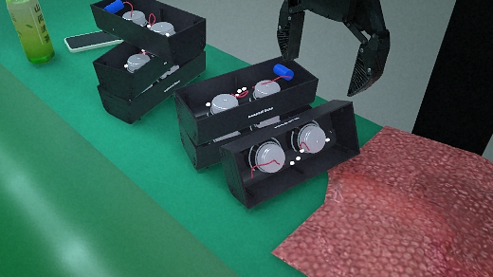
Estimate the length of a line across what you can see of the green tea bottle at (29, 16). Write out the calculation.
Real size ≈ 6.5 cm
Endpoints: (13, 23), (42, 12)
Size in pixels = √((42 - 13)² + (23 - 12)²) = 31 px
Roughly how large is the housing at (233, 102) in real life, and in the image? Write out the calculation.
Real size ≈ 23.7 cm
Endpoints: (179, 119), (316, 77)
Size in pixels = √((316 - 179)² + (119 - 77)²) = 143 px
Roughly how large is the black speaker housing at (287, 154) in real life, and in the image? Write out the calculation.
Real size ≈ 23.2 cm
Endpoints: (226, 180), (356, 127)
Size in pixels = √((356 - 226)² + (180 - 127)²) = 140 px
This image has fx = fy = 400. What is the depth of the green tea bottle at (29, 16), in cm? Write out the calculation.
Depth = focal length × real size / size in pixels = 400 × 6.5 / 31 = 83.9 cm
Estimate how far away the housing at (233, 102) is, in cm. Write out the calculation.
Depth = focal length × real size / size in pixels = 400 × 23.7 / 143 = 66.3 cm
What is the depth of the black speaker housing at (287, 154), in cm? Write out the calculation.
Depth = focal length × real size / size in pixels = 400 × 23.2 / 140 = 66.3 cm
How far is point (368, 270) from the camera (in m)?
0.496
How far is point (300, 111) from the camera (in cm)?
73.9
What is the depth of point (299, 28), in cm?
55.8
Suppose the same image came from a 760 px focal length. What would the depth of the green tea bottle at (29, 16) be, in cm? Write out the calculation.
Depth = focal length × real size / size in pixels = 760 × 6.5 / 31 = 159.4 cm
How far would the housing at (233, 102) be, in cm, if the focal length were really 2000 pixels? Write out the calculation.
Depth = focal length × real size / size in pixels = 2000 × 23.7 / 143 = 331.5 cm
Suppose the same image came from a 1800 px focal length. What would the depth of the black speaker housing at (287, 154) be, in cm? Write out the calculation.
Depth = focal length × real size / size in pixels = 1800 × 23.2 / 140 = 298.3 cm
